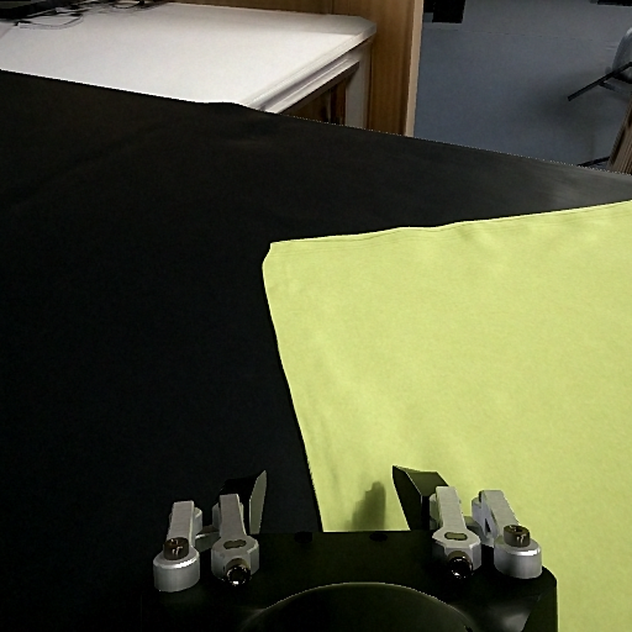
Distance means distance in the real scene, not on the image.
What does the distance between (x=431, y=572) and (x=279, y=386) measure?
0.178 metres

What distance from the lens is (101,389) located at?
0.932 ft

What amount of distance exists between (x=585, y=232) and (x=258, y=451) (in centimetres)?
31.4

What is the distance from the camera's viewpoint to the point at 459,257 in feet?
1.225

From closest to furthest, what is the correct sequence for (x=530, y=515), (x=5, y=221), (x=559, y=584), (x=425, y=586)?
(x=425, y=586) → (x=559, y=584) → (x=530, y=515) → (x=5, y=221)

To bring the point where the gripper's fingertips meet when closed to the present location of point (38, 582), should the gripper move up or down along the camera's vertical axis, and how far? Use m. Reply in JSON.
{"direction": "down", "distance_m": 0.039}

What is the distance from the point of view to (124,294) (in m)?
0.350

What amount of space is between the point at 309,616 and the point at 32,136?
2.121 feet

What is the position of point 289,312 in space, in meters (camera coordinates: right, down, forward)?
(-0.018, -0.002, 0.327)

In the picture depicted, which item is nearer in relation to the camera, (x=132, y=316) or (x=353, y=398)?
(x=353, y=398)

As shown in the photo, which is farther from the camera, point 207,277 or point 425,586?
point 207,277

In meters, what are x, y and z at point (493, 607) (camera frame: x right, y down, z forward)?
(0.036, 0.059, 0.099)

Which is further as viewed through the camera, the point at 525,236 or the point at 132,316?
the point at 525,236

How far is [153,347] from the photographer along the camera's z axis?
12.17 inches

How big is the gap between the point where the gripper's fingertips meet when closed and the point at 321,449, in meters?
0.022

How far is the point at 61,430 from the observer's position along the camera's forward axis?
26.3cm

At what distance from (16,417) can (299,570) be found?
0.223 metres

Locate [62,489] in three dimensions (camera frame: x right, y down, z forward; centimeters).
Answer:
(-12.2, 8.4, 23.8)

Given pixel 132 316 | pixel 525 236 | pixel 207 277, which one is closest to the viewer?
pixel 132 316

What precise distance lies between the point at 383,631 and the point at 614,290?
338 mm

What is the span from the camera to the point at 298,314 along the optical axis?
326 millimetres

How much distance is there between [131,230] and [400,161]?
0.897ft

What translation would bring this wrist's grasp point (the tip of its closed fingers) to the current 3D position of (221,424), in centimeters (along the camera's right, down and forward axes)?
(-5.7, -1.4, 3.8)

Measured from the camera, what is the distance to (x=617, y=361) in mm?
290

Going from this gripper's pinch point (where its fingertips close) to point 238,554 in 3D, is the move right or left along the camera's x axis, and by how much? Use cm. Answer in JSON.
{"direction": "left", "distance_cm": 2.3}

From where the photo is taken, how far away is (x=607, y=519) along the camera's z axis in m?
0.220

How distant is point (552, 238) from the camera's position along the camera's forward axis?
1.277 ft
